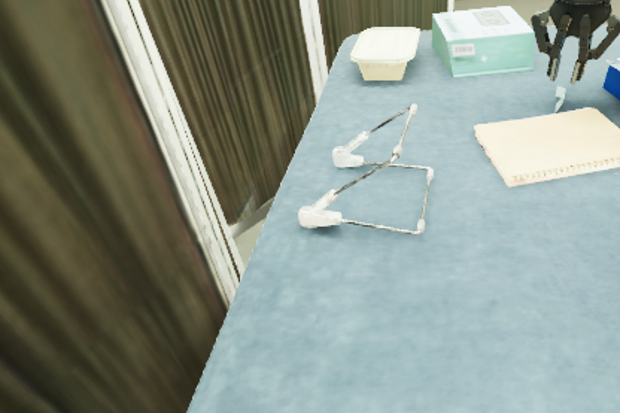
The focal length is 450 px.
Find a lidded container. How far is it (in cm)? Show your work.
Location: (389, 41)
Opposite edges: (354, 44), (416, 44)
Apparent size = 416 − 354 = 62 px
Actual size ≈ 13.0 cm
Depth = focal length × actual size / apparent size = 450 × 13.0 / 62 = 94.4 cm
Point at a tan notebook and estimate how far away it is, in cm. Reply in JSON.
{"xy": [604, 146], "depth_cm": 65.9}
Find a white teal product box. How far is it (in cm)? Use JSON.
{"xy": [495, 54], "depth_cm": 88.0}
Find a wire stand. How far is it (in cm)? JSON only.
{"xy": [313, 219], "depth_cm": 58.3}
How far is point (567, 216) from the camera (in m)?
0.568
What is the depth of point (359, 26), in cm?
144.1
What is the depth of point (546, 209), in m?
0.582
